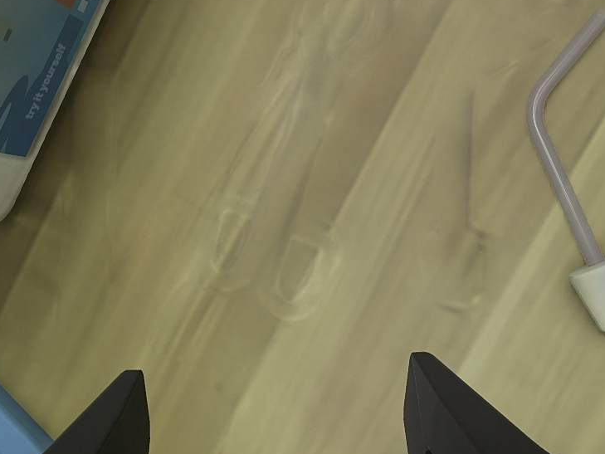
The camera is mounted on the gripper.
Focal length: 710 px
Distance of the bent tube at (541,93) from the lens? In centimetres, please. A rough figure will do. 30
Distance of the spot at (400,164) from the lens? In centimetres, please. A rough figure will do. 32
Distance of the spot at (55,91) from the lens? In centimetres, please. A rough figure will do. 35
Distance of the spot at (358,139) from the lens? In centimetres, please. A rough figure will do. 33
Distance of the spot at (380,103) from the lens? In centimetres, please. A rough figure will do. 33
